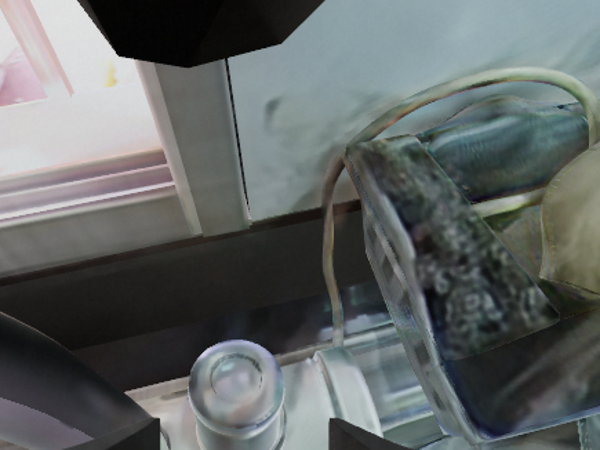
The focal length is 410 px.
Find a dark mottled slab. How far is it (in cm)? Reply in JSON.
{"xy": [457, 254], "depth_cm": 17.6}
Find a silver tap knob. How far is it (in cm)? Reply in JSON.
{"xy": [250, 421], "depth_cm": 13.7}
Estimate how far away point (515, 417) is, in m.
0.150
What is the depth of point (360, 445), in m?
0.078
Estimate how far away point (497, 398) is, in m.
0.153
